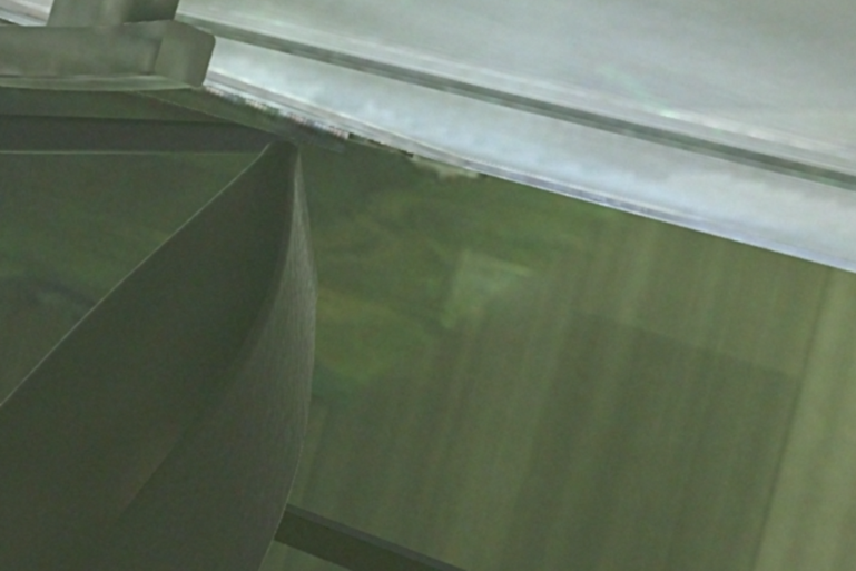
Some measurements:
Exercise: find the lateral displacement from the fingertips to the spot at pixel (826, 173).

right by 4.2 cm

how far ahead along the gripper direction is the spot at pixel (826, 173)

10.5 cm

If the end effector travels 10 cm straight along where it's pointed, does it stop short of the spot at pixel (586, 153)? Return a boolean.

true

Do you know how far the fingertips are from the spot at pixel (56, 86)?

9.9 cm

